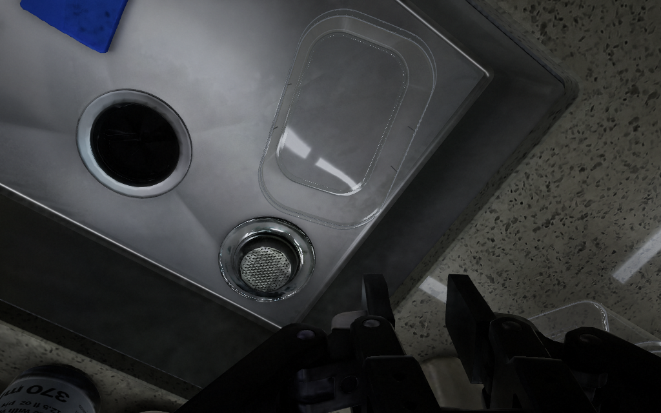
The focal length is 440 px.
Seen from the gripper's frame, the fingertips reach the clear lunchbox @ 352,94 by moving 2 centimeters to the left, 7 centimeters up and 31 centimeters forward.
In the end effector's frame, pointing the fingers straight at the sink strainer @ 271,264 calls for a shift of 10 centimeters to the left and 11 centimeters down.
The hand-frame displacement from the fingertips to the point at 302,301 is 7 centimeters to the left, 17 centimeters down and 34 centimeters forward.
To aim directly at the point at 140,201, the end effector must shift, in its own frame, down.
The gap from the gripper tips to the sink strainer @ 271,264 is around 34 centimeters.
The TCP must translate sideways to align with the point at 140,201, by 25 centimeters to the left.
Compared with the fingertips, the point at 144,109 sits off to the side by 23 centimeters to the left.
